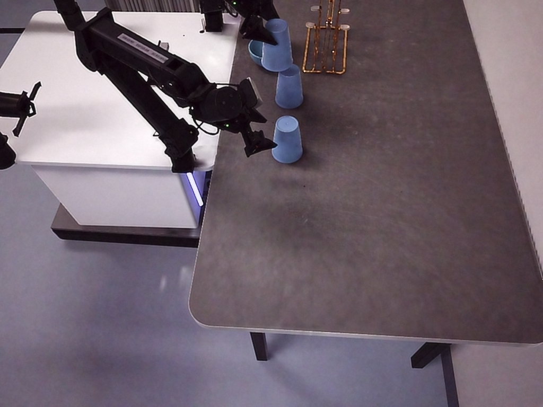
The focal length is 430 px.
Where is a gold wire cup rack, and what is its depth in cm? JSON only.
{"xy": [309, 24], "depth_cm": 124.0}
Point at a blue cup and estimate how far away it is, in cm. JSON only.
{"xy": [274, 55], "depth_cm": 108.4}
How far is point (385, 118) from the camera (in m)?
1.224
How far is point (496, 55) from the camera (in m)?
1.244
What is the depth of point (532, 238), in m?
1.017
